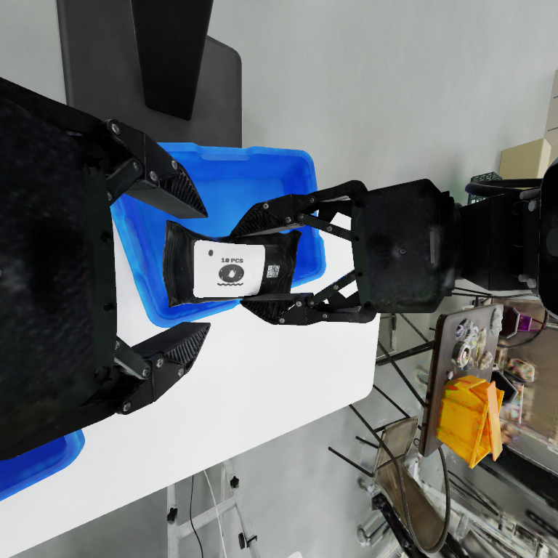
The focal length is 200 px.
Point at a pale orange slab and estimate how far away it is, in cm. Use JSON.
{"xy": [492, 407], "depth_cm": 88.8}
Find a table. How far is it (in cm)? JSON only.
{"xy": [245, 519], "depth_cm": 84.2}
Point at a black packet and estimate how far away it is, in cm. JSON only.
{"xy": [247, 261], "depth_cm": 18.8}
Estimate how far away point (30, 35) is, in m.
0.721
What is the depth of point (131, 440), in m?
0.349
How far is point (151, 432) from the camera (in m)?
0.363
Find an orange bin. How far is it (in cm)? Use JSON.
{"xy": [461, 400], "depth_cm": 94.9}
